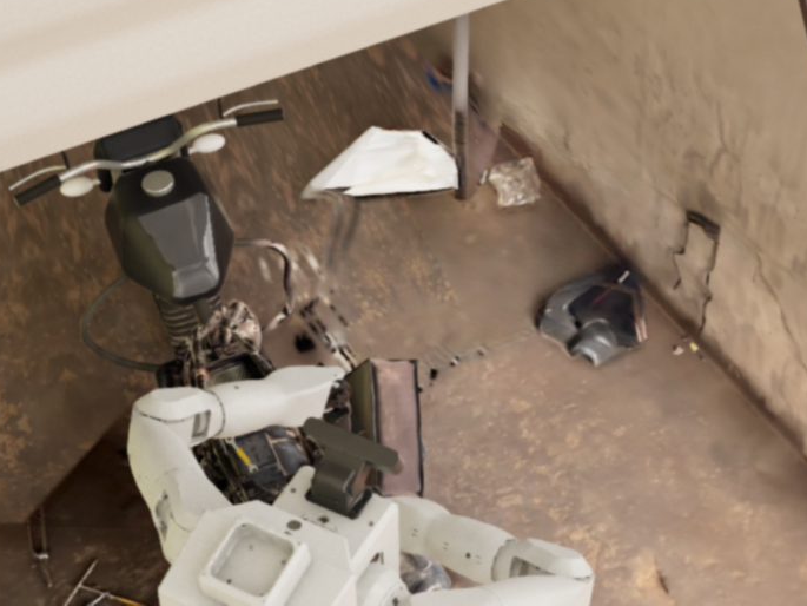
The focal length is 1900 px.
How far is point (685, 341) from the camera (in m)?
5.539
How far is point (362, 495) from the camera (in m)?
3.117
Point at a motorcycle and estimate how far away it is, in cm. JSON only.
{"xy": [163, 183], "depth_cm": 471.5}
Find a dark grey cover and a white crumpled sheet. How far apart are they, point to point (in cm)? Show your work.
Dark grey cover: at (603, 324), depth ≈ 550.3 cm
White crumpled sheet: at (364, 172), depth ≈ 583.4 cm
Offset across the image ≈ 82.5 cm
Depth offset = 583.4 - 550.3 = 33.1 cm
Total distance = sqrt(offset across the image^2 + depth offset^2) = sqrt(82.5^2 + 33.1^2) = 88.9 cm
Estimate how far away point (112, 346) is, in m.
5.586
